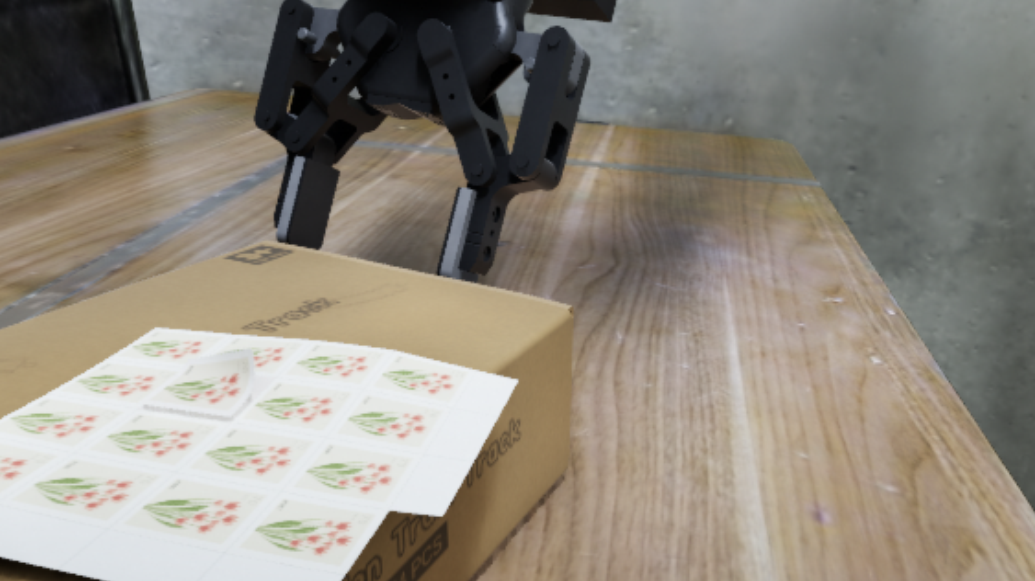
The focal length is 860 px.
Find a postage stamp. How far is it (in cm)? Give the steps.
Pixel: (217, 377)
Endpoints: (149, 394), (255, 379)
Size in pixels = sqrt((255 - 149)^2 + (394 - 379)^2) = 107 px
Physical size ≈ 2.6 cm
Distance = focal length * physical size / size in pixels = 860 * 2.6 / 107 = 20.9 cm
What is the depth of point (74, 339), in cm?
25.4
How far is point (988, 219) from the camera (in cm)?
105.8
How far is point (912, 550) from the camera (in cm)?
30.6
